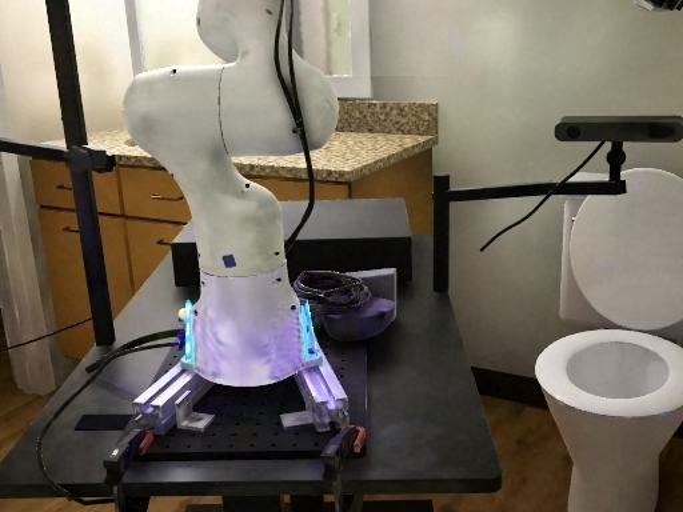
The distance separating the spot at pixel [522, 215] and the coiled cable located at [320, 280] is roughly 1.2 metres.
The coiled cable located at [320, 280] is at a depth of 1.3 metres.
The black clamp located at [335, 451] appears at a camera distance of 0.8 metres.
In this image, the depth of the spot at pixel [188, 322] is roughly 1.0 metres.
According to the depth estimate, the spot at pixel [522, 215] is 2.3 metres from the camera.
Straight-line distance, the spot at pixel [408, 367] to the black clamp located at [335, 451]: 0.3 metres.
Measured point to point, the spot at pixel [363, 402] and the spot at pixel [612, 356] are 1.2 metres apart.
